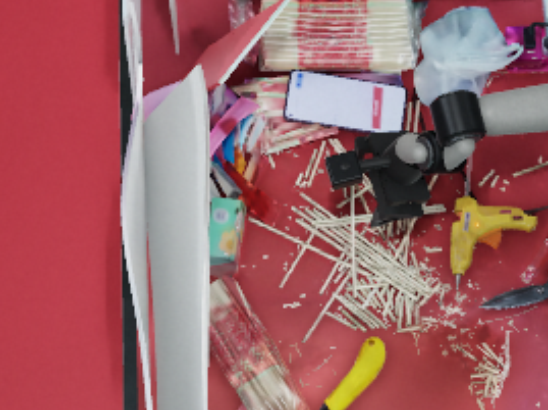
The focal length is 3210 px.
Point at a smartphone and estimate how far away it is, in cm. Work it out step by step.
Position in the image: (341, 105)
Endpoints: (285, 94), (405, 113)
Size in pixels = √((405 − 285)² + (113 − 94)²) = 121 px
Real size ≈ 16.7 cm
Depth = focal length × real size ÷ size in pixels = 3210 × 16.7 ÷ 121 = 443.0 cm
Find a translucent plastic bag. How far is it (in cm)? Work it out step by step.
Position in the image: (449, 58)
Endpoints: (417, 93), (494, 24)
Size in pixels = √((494 − 417)² + (93 − 24)²) = 103 px
Real size ≈ 14.7 cm
Depth = focal length × real size ÷ size in pixels = 3210 × 14.7 ÷ 103 = 458.1 cm
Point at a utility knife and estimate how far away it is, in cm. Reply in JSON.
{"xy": [349, 390], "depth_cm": 426.8}
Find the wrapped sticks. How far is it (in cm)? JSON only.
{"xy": [257, 386], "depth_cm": 425.0}
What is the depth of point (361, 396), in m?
4.29
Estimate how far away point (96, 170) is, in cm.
438.7
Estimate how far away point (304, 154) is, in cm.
440.8
